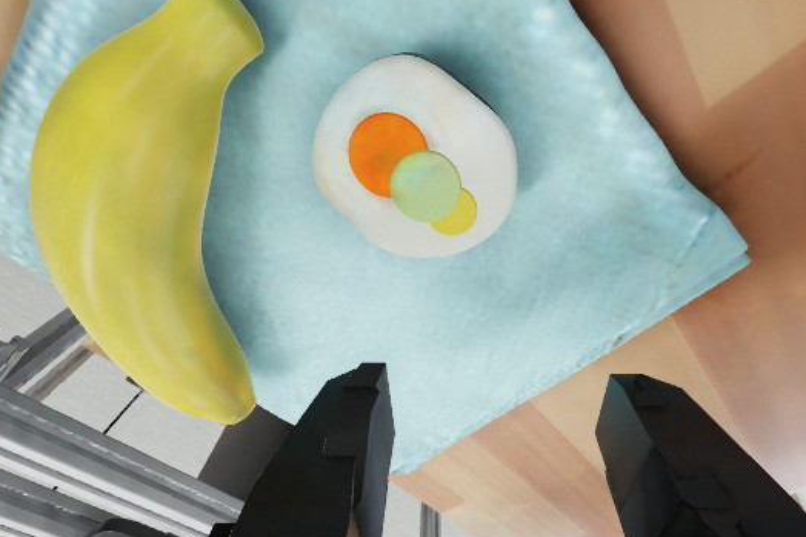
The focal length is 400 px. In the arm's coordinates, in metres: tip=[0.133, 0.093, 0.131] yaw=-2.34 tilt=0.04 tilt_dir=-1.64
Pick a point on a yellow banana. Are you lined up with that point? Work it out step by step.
Yellow banana: pixel (146, 196)
Going straight down, the gripper lands at: (483, 318)
Error right in the image ≈ -0.067 m
Error up in the image ≈ 0.044 m
Image right, in the arm's axes = (cos(yaw), sin(yaw)) = (cos(-2.34), sin(-2.34)) = (-0.696, -0.718)
Image up, in the arm's axes = (-sin(yaw), cos(yaw)) = (0.718, -0.696)
Move = error right · image right + error up · image up = -0.067 · (-0.696, -0.718) + 0.044 · (0.718, -0.696) = (0.078, 0.017) m
New position = tip + move = (0.133, 0.093) + (0.078, 0.017) = (0.211, 0.110) m
Length of the move = √(0.078² + 0.017²) = 0.080 m
Lined up (within 0.02 m)? 0.080 ≥ 0.02, so no
